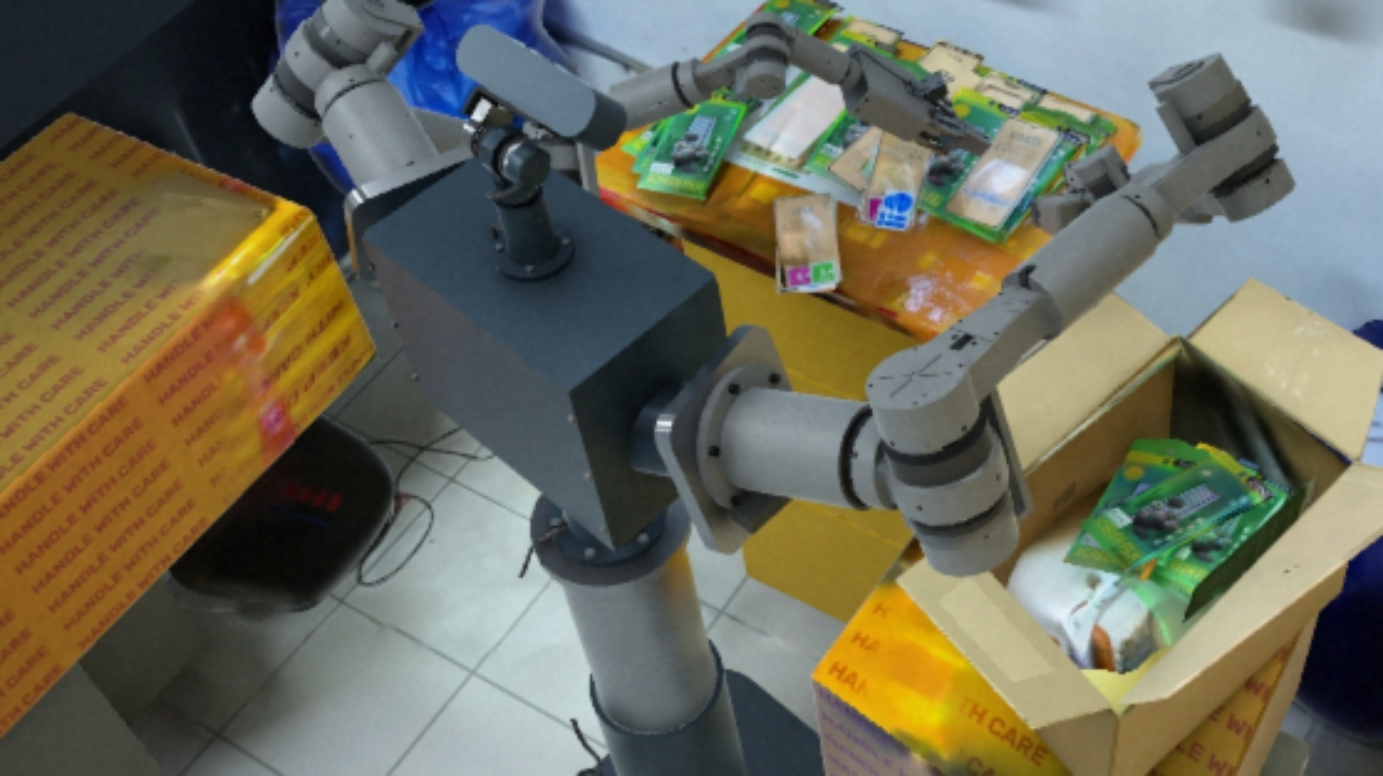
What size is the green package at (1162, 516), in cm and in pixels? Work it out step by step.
Physical size ≈ 18.8 cm
Endpoints: (1102, 547), (1250, 473)
Size in pixels = sqrt((1250 - 1102)^2 + (547 - 473)^2) = 165 px
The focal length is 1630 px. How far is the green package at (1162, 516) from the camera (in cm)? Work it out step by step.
Depth = focal length * physical size / size in pixels = 1630 * 18.8 / 165 = 185.7 cm
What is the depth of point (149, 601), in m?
2.758
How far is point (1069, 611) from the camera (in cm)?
173.8
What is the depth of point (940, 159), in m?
2.090
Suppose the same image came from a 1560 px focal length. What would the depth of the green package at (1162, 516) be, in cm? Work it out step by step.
Depth = focal length * physical size / size in pixels = 1560 * 18.8 / 165 = 177.7 cm
